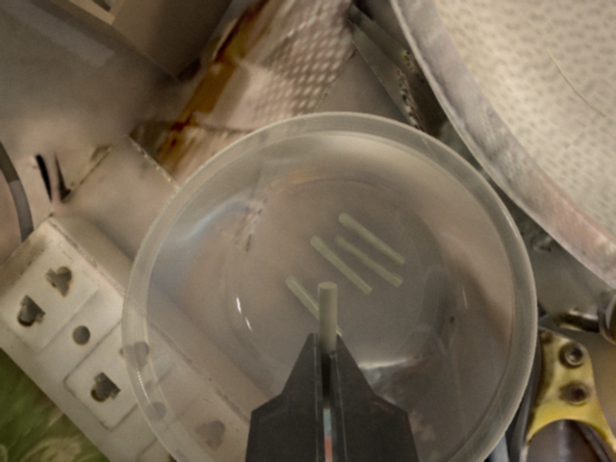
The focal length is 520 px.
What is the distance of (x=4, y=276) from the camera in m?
0.187

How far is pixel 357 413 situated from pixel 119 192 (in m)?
0.158

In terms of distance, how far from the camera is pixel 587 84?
0.185 meters

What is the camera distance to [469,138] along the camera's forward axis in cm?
10.7

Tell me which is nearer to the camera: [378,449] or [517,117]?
[378,449]

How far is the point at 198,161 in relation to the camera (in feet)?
0.687

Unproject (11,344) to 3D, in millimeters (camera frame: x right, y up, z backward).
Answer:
(-107, -41, -187)

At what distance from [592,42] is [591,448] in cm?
15.0

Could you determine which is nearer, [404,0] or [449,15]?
[404,0]

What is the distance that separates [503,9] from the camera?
18.5 centimetres

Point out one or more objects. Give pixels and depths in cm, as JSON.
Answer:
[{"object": "cord", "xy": [10, 170], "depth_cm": 20.1}, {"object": "greyish-beige rod", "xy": [297, 289], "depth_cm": 19.8}, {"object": "pin", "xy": [329, 250], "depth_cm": 19.6}]

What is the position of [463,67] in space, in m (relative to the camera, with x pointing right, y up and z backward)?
(0.032, 0.034, -0.107)

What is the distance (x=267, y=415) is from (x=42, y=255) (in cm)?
13.2

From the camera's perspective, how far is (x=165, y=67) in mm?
189

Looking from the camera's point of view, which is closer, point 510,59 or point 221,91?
point 510,59

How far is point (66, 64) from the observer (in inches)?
8.42

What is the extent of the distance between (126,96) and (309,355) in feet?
0.493

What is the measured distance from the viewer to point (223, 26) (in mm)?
208
